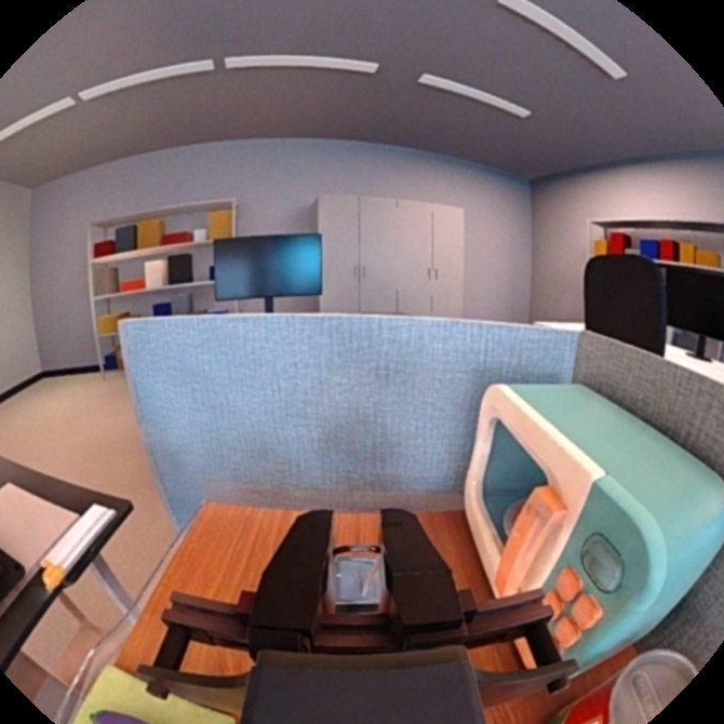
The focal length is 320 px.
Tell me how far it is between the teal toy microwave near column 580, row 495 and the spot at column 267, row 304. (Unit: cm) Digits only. 173.7
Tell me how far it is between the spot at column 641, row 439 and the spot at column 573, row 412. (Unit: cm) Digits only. 5.7
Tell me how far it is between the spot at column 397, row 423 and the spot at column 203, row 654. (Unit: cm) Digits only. 30.7
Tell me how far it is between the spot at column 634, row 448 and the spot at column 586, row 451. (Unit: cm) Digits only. 4.0
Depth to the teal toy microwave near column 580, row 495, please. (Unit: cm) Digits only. 12.7
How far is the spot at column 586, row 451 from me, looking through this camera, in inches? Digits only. 5.6
